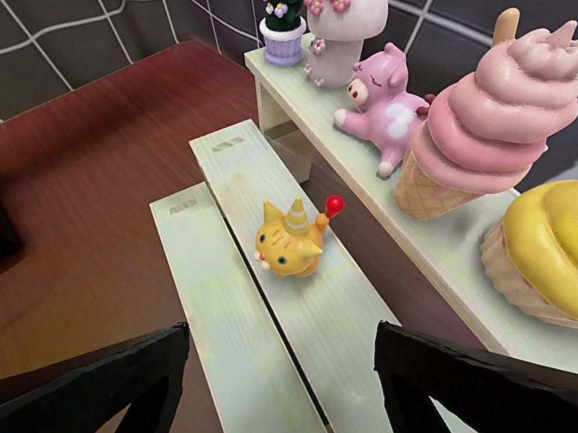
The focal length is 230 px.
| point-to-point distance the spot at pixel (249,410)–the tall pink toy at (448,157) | 20.2 centimeters. |
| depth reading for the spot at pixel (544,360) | 8.8 centimeters. |
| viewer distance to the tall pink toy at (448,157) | 7.9 centimeters. |
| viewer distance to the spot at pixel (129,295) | 24.8 centimeters. |
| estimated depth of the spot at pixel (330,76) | 15.6 centimeters. |
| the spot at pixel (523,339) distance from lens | 9.1 centimeters. |
